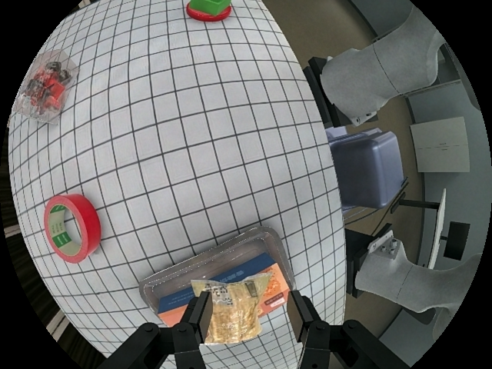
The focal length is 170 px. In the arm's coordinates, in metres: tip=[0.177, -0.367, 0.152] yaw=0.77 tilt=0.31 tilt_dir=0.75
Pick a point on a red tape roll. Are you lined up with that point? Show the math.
Red tape roll: pixel (71, 250)
Spot straight below the gripper: (217, 239)
Offset right in the image: about -0.249 m
Offset up in the image: about -0.016 m
Image right, in the arm's axes = (cos(yaw), sin(yaw)) = (cos(0.77), sin(0.77)) = (0.718, 0.696)
Image up, in the arm's axes = (-sin(yaw), cos(yaw)) = (-0.696, 0.718)
Move = offset right * image right + offset up * image up = -0.249 * (0.718, 0.696) + (-0.016) * (-0.696, 0.718) = (-0.168, -0.185) m
Target = tip + move = (0.177, -0.367) + (-0.168, -0.185) = (0.009, -0.552) m
Length of the move = sqrt((-0.168)^2 + (-0.185)^2) = 0.250 m
Lined up (within 0.02 m)? 0.250 >= 0.02, so no
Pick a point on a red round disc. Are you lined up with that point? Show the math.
Red round disc: pixel (199, 14)
Spot straight below the gripper: (217, 239)
Offset right in the image: about -0.057 m
Offset up in the image: about 0.418 m
Image right, in the arm's axes = (cos(yaw), sin(yaw)) = (cos(0.77), sin(0.77)) = (0.718, 0.696)
Image up, in the arm's axes = (-sin(yaw), cos(yaw)) = (-0.696, 0.718)
Move = offset right * image right + offset up * image up = -0.057 * (0.718, 0.696) + 0.418 * (-0.696, 0.718) = (-0.332, 0.260) m
Target = tip + move = (0.177, -0.367) + (-0.332, 0.260) = (-0.155, -0.107) m
Length of the move = sqrt((-0.332)^2 + 0.260^2) = 0.422 m
Lined up (within 0.02 m)? 0.422 >= 0.02, so no
